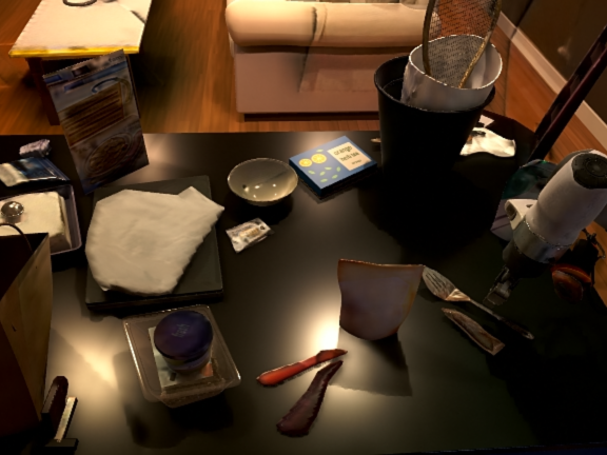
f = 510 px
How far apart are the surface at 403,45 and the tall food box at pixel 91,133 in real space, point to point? 191.6 centimetres.
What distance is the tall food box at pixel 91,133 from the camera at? 119.0 centimetres.
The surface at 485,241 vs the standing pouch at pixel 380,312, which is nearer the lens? The standing pouch at pixel 380,312.
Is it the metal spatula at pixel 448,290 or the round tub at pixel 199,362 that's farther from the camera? The metal spatula.
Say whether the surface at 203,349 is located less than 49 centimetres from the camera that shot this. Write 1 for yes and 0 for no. 0
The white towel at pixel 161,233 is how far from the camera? 109.8 centimetres.
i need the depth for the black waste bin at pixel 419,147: 117.5 centimetres.
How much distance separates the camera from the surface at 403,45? 264.2 centimetres.
